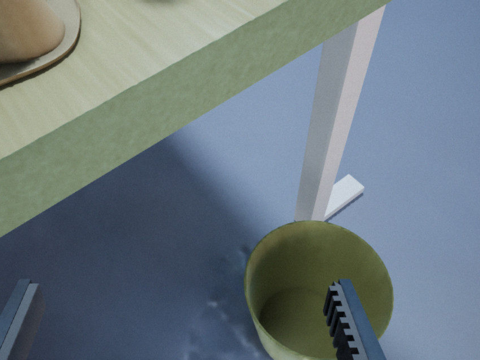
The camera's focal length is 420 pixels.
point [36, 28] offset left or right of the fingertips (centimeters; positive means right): -7.6
